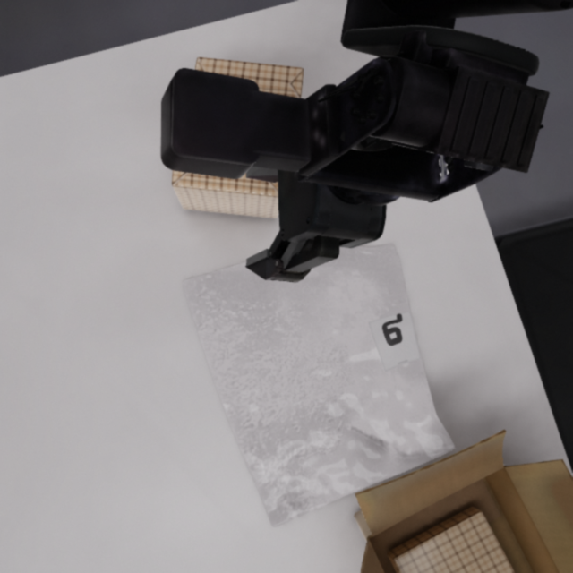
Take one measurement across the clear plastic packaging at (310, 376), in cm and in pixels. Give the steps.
Actual size ≈ 21.0 cm
Edge pixels: (223, 405), (417, 341)
Apparent size = √((417 - 223)² + (405 - 341)²) = 204 px
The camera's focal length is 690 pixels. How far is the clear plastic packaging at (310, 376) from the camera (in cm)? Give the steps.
Depth = focal length × actual size / apparent size = 690 × 21.0 / 204 = 71.0 cm
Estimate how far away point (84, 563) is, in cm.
68.0
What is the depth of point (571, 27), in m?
1.633
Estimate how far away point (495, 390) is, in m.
0.716
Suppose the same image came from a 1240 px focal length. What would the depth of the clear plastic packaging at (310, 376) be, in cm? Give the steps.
Depth = focal length × actual size / apparent size = 1240 × 21.0 / 204 = 127.6 cm
